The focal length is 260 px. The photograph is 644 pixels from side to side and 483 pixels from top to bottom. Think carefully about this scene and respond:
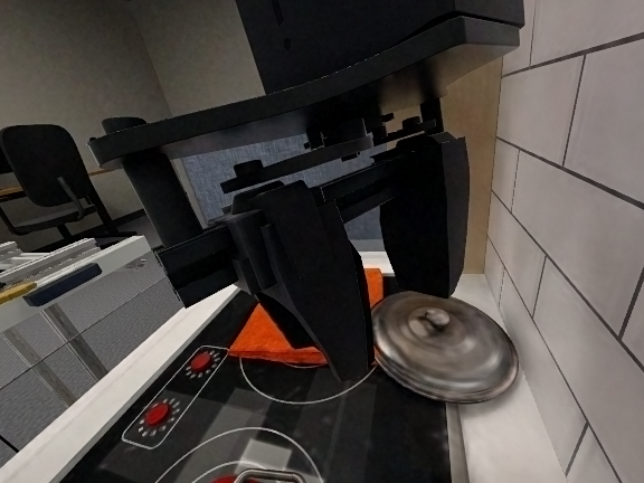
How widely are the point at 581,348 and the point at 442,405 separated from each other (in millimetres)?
68

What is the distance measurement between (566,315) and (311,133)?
11.7 cm

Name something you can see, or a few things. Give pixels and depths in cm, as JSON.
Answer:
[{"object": "silver pot lid", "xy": [461, 372], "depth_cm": 13.6}, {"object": "metal pan", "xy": [290, 475], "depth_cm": 9.0}]

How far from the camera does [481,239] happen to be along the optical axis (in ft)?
0.701

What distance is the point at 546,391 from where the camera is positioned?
117mm

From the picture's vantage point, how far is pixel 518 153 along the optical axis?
0.467ft

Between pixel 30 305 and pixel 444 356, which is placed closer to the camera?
pixel 444 356

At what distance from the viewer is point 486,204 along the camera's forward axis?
0.201 meters

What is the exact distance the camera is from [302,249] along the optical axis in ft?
0.148

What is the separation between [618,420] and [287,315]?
0.099 metres

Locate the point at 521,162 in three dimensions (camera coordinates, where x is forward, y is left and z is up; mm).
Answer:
(138, -106, 42)

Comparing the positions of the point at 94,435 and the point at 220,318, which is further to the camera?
the point at 220,318

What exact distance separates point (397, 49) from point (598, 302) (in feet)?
0.328

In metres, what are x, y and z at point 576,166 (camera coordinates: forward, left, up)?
(0.091, -0.089, 0.027)

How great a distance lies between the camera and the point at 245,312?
0.756ft

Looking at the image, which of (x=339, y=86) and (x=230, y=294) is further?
(x=230, y=294)

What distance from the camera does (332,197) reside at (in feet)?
0.199

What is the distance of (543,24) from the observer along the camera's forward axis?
0.111 m
